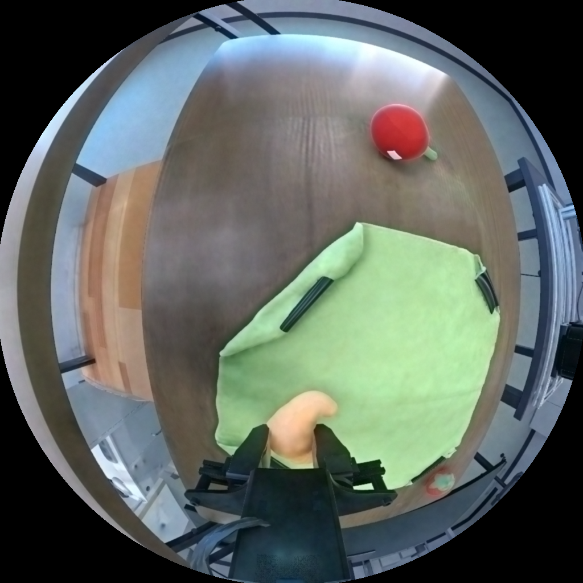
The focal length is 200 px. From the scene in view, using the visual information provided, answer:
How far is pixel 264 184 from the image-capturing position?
0.145 metres

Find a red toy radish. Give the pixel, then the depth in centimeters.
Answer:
(394, 122), 10.0 centimeters

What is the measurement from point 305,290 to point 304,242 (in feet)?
0.117

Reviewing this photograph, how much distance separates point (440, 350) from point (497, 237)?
160mm

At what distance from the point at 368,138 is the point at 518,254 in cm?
25.0

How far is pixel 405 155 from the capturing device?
0.117 m

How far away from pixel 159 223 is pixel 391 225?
0.196 metres

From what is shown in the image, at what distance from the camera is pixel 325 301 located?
0.145m

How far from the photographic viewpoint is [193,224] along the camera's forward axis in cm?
14.5

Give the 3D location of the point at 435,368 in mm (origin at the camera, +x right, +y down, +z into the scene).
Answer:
(132, 70, 145)

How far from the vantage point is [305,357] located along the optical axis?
0.145m

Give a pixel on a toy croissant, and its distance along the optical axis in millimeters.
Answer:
(292,424), 105 millimeters

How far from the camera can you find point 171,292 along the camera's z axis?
146mm

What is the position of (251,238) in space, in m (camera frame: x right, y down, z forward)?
(-0.029, -0.039, 0.145)

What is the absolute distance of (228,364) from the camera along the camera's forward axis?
145 mm

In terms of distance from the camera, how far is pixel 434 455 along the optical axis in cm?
14.8
